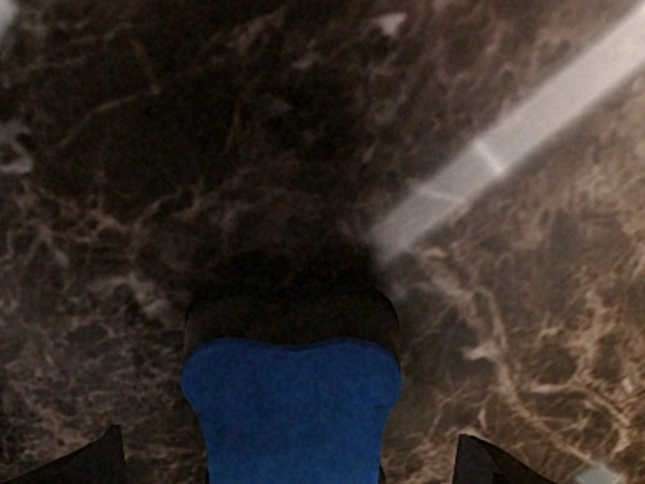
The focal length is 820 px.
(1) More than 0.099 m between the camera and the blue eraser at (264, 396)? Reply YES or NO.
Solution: YES
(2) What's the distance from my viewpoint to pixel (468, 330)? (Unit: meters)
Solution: The depth is 0.162 m.
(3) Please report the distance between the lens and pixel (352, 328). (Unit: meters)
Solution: It's 0.143 m away.
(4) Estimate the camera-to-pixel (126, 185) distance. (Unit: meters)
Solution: Maybe 0.141 m.
